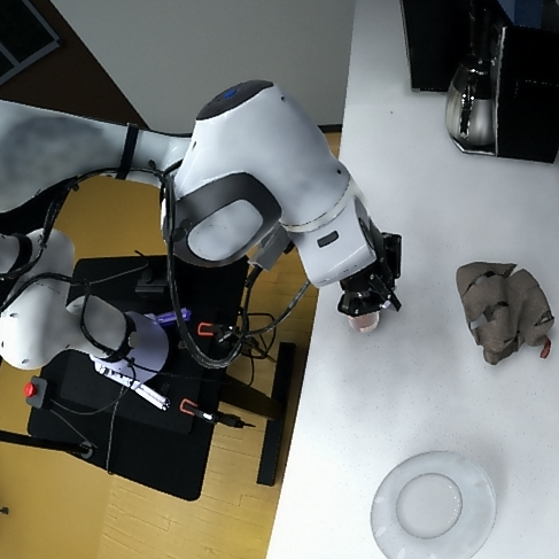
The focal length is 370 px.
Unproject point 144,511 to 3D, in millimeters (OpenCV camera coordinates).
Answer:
(-647, 1103, 1468)

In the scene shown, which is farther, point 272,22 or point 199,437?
point 272,22

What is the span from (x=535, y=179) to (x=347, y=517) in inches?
32.96

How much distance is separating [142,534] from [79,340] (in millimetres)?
1409

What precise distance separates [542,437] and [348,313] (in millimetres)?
455

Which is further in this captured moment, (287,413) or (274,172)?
(287,413)

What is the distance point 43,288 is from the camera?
51.6cm

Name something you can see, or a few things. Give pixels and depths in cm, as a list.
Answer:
- clear bowl (435, 535): 48.9 cm
- brown towel (506, 336): 53.5 cm

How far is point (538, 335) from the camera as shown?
54.4 centimetres

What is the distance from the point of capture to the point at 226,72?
189.9cm

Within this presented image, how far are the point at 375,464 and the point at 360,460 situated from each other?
2.8cm

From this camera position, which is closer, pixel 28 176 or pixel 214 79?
pixel 28 176

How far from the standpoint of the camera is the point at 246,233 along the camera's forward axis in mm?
321

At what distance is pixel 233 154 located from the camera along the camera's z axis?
29.0cm

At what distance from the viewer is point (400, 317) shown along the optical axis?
691mm

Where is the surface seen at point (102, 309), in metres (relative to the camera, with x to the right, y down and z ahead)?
(-0.332, 0.052, 0.649)

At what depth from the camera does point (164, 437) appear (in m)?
0.768

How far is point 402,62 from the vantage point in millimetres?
1042
